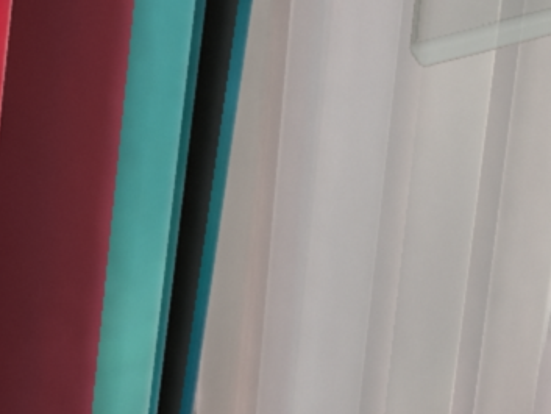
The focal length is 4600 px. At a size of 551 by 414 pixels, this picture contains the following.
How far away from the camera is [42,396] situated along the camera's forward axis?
0.569 metres

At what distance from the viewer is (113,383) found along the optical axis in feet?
1.836

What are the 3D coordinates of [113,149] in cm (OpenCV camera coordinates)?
(-1.9, -0.7, 53.7)

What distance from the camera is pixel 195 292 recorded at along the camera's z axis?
56.6cm

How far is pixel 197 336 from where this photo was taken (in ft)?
1.874

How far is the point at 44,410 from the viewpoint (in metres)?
0.570

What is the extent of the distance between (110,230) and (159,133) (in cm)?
1.4

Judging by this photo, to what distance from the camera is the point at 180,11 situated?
1.730ft

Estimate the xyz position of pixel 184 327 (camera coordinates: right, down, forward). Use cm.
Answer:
(-1.1, 1.5, 57.0)

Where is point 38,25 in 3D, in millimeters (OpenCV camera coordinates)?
(-28, -21, 539)

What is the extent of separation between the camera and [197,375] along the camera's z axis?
57.7 cm

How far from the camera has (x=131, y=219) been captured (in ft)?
1.783

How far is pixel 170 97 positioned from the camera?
1.756 ft

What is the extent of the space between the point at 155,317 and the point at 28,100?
32 millimetres
